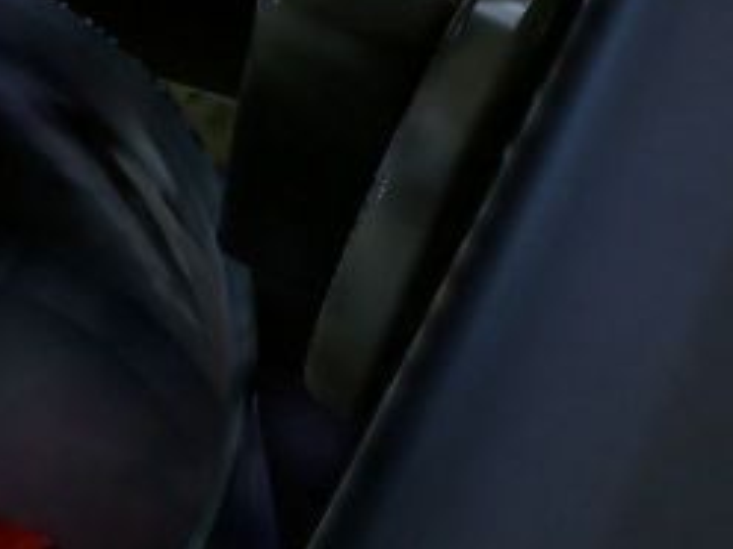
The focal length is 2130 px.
Q: If I drew a straight line from the spot at pixel <75, 394> to the spot at pixel <566, 544>, how long would it be (millimeters)? Answer in a sentence.
A: Between the spot at pixel <75, 394> and the spot at pixel <566, 544>, the distance is 342 millimetres.
Q: If you measured from the camera, would the spot at pixel <468, 429> or the spot at pixel <75, 394> be closer? Answer in a sentence.
A: Of the spot at pixel <468, 429> and the spot at pixel <75, 394>, nearest the camera position is the spot at pixel <468, 429>.
Q: State how much farther from the camera the spot at pixel <66, 337> is than the spot at pixel <566, 544>. (in millimeters) Answer in a sentence.
A: Behind the spot at pixel <566, 544>, at a greater camera distance, sits the spot at pixel <66, 337>, by 344 millimetres.
Q: For this image, is the spot at pixel <394, 447> less than 60 millimetres away from the camera? (Y/N)
A: N
Q: Looking at this photo, what's the depth of the spot at pixel <113, 104> (millimeters)? Answer in a sentence.
A: From the viewpoint of this photo, the spot at pixel <113, 104> is 379 millimetres away.
